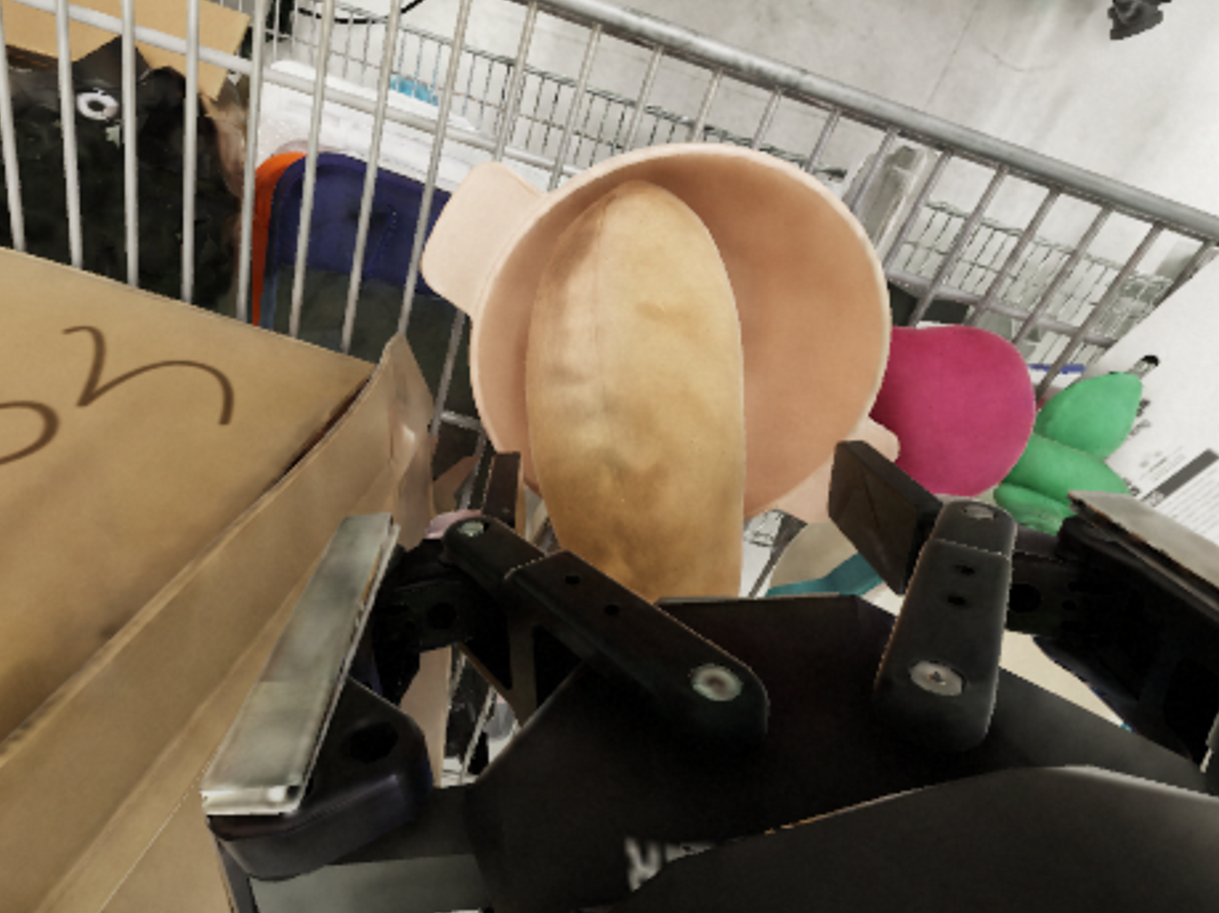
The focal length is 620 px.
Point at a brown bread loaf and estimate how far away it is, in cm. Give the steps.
Location: (644, 378)
Edges: (525, 395), (742, 389)
Apparent size = sqrt((742 - 525)^2 + (395 - 389)^2) = 217 px
Actual size ≈ 6.0 cm
Depth = focal length * actual size / apparent size = 620 * 6.0 / 217 = 17.1 cm
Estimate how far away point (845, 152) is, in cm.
85.9
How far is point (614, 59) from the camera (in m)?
0.818
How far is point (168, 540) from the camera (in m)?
0.128
